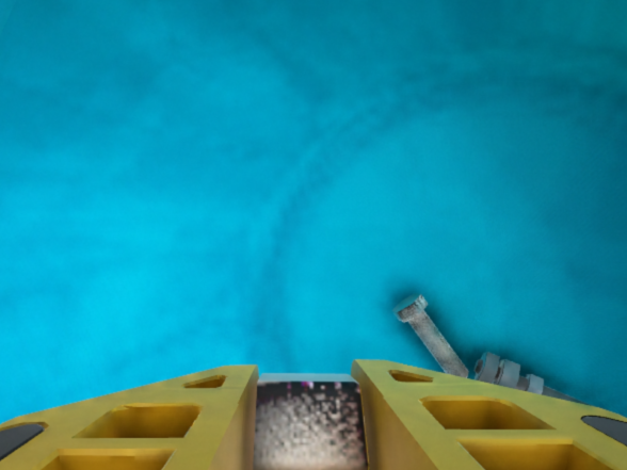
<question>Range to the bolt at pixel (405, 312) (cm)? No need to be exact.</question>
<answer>Approximately 19 centimetres</answer>
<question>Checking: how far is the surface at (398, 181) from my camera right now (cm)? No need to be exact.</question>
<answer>Approximately 19 centimetres</answer>
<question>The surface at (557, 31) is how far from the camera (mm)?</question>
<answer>Approximately 146 millimetres</answer>
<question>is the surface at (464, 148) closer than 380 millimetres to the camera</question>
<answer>Yes</answer>
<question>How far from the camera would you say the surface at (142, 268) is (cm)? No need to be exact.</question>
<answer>Approximately 16 centimetres</answer>
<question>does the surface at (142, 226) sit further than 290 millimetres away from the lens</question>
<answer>No</answer>
